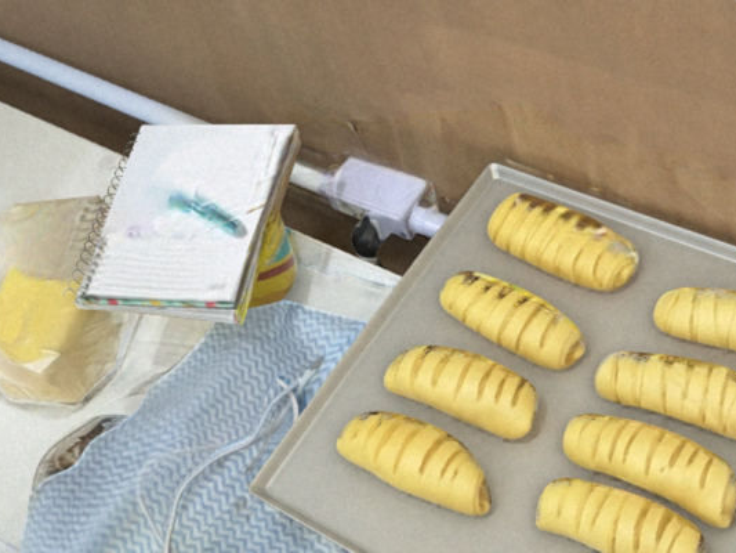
The camera is separated from the spiral notebook at (184, 220) by 46.5 inches.
From the viewpoint of this photo, the point at (72, 248) is 50.9 inches away.
Between the pastry at (496, 404) and the spiral notebook at (184, 220), the distance is 13.8 inches.
